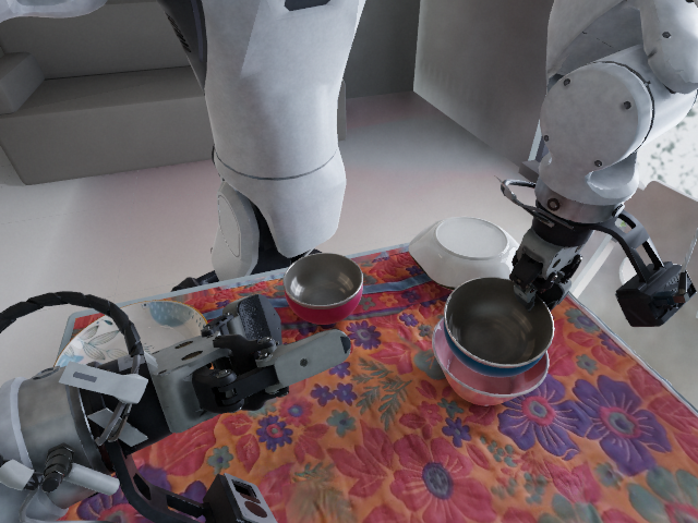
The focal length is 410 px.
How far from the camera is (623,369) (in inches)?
22.07

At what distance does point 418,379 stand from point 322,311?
16.3 cm

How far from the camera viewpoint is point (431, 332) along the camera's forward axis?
61.9 centimetres

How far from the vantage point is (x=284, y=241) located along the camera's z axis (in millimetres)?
778

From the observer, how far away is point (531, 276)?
430 millimetres

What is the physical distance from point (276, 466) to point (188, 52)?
553 mm

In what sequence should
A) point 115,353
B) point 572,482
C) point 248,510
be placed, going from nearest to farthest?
point 248,510 → point 572,482 → point 115,353

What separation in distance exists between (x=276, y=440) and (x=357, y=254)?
0.380 metres

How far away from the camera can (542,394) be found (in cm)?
53.3

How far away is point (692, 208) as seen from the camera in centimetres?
60.0

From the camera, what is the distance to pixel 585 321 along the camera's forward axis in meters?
0.628

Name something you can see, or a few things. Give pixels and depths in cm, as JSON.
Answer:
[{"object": "bowl", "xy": [493, 327], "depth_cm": 53.1}]

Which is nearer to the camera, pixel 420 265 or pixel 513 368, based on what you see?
pixel 513 368

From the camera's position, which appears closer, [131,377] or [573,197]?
[131,377]

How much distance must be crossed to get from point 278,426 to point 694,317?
621mm

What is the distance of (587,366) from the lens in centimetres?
56.6

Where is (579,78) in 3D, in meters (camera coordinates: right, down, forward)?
(0.165, -0.131, 0.294)

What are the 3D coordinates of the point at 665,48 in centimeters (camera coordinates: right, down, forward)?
(21.0, -14.2, 27.3)
